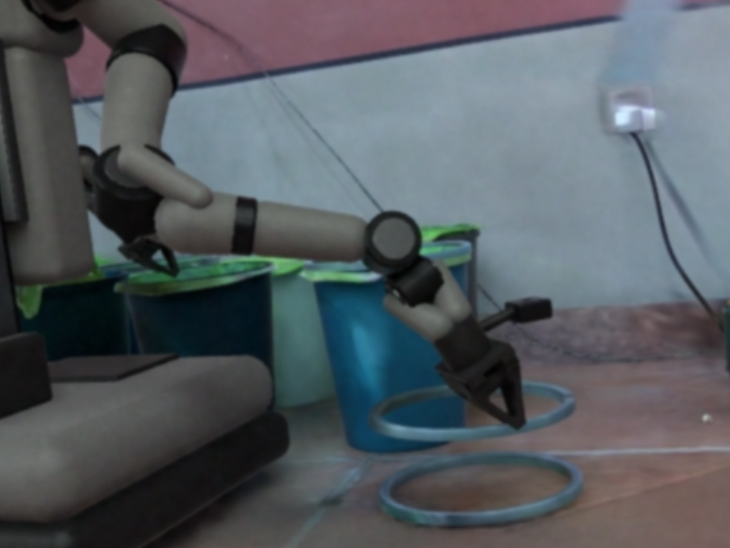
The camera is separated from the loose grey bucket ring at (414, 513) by 115.3cm.
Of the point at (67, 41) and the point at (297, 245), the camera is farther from the point at (67, 41).
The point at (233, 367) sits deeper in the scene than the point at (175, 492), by 18.4cm.
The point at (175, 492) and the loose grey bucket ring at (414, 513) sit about 28.0cm from each other.
